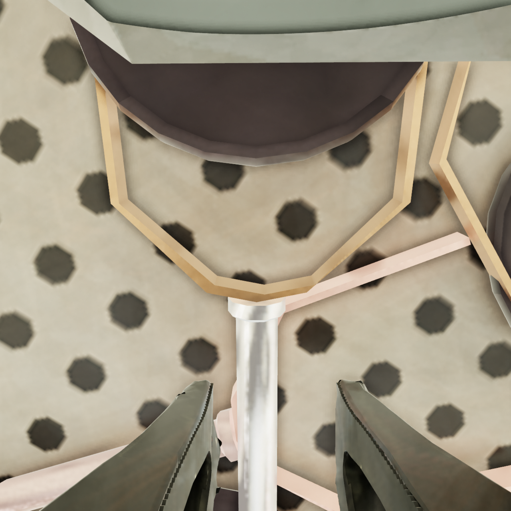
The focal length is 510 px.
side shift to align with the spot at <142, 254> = left by 3 cm
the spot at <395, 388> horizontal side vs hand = right
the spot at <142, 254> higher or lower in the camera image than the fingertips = higher
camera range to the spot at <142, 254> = 12 cm
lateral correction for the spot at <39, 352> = left
